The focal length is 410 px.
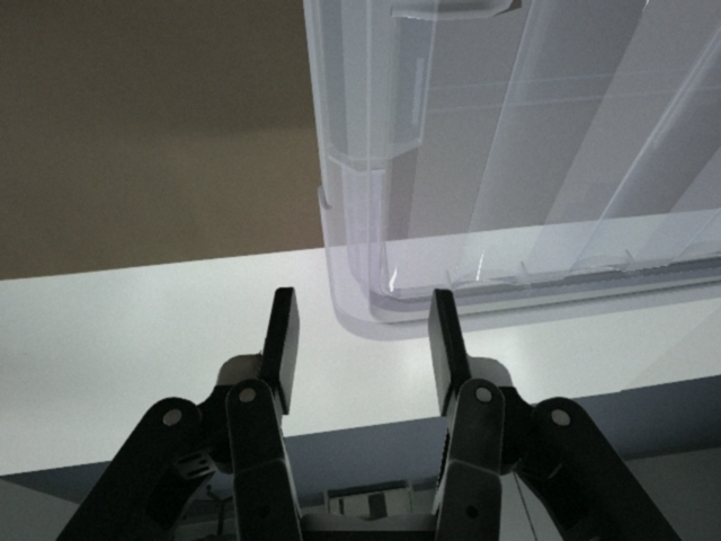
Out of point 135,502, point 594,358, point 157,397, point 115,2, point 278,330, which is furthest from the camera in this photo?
point 594,358

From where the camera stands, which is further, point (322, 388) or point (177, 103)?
point (322, 388)

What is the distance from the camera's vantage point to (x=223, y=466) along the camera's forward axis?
10.4 cm

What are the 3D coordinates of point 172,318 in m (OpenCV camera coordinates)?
(-0.232, 0.059, 0.504)

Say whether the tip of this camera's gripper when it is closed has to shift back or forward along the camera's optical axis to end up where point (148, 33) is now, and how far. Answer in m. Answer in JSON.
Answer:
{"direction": "forward", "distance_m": 0.109}

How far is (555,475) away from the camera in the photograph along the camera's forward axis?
0.373 ft

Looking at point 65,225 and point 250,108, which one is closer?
point 250,108

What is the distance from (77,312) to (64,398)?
0.831 ft

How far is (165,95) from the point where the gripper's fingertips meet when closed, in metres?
0.240

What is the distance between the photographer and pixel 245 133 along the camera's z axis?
0.321 metres

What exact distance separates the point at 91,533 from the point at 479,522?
7.9cm

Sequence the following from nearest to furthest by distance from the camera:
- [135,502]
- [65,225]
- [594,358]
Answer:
1. [135,502]
2. [65,225]
3. [594,358]

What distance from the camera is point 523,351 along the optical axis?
707 millimetres

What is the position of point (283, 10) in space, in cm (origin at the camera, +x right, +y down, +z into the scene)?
(-4.9, -16.4, 25.9)

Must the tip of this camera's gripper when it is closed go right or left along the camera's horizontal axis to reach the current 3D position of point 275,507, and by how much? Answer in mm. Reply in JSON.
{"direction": "left", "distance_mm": 19}

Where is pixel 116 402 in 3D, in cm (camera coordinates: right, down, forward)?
(-39.7, 21.6, 66.6)

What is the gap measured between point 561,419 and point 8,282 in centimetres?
52.1

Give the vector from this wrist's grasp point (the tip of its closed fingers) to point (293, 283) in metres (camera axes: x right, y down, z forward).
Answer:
(-0.080, 0.005, 0.330)

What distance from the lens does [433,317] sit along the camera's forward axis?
0.465 feet

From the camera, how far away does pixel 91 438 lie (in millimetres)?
771

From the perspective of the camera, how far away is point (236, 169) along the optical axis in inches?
13.59

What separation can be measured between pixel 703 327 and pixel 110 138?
3.046 ft

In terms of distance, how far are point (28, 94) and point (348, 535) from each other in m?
0.343

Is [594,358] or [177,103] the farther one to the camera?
[594,358]

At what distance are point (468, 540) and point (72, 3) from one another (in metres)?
0.328

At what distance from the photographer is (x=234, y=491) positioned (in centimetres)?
8.6

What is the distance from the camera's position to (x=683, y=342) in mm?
771
